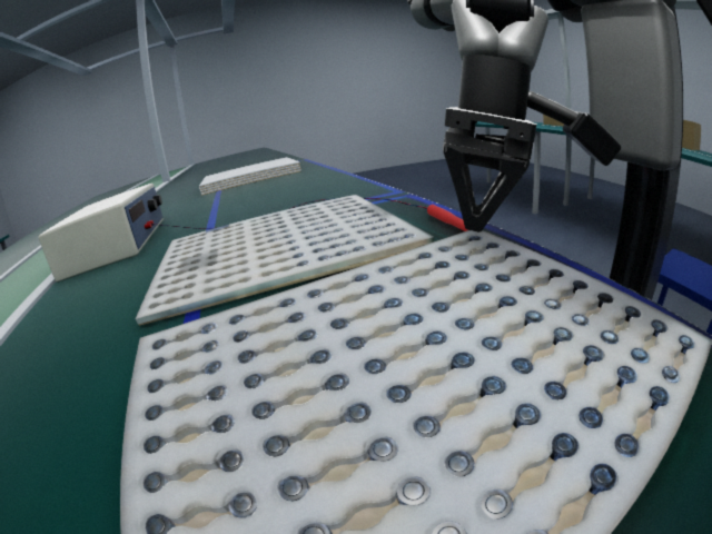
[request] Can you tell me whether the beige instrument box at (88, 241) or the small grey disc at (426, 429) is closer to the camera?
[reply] The small grey disc
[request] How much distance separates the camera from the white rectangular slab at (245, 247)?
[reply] About 38.2 centimeters
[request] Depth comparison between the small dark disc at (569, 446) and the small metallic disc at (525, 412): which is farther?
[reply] The small metallic disc
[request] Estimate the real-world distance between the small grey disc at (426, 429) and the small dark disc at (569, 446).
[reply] About 6.0 centimeters
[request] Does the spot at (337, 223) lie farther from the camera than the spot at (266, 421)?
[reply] Yes
